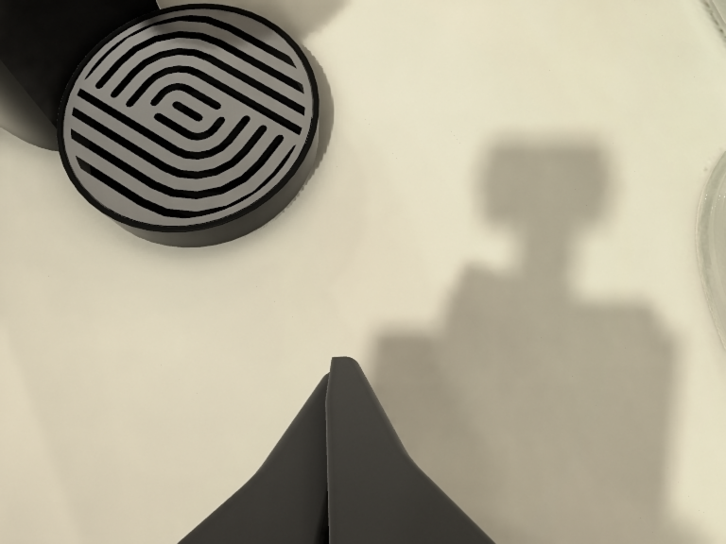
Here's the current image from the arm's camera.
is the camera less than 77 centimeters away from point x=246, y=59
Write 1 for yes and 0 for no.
1
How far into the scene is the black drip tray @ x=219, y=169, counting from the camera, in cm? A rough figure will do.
34
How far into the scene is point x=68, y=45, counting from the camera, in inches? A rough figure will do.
13
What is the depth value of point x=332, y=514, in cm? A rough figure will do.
6
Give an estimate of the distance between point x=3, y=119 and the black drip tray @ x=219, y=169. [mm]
93
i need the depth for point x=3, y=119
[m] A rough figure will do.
0.33
